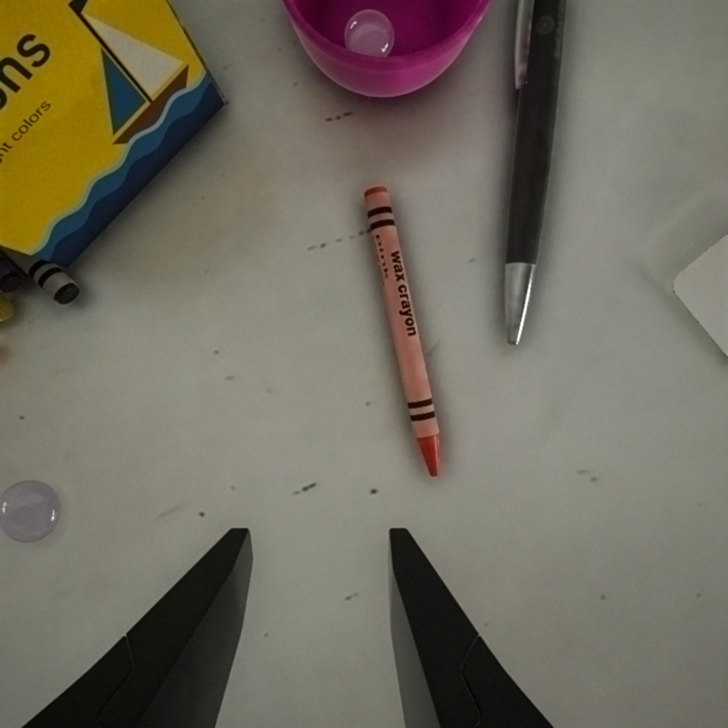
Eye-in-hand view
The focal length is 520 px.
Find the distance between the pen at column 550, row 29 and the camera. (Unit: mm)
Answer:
156 millimetres
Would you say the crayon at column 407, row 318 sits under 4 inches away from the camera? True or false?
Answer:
false
